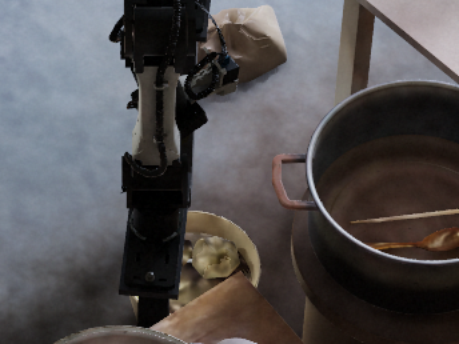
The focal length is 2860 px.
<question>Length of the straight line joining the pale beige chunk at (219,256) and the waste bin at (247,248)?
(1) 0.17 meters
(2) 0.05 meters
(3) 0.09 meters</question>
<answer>(2)</answer>
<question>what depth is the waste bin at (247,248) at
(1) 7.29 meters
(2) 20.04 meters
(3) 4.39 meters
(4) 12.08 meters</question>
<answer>(3)</answer>
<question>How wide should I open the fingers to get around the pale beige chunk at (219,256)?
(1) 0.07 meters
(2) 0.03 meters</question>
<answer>(1)</answer>
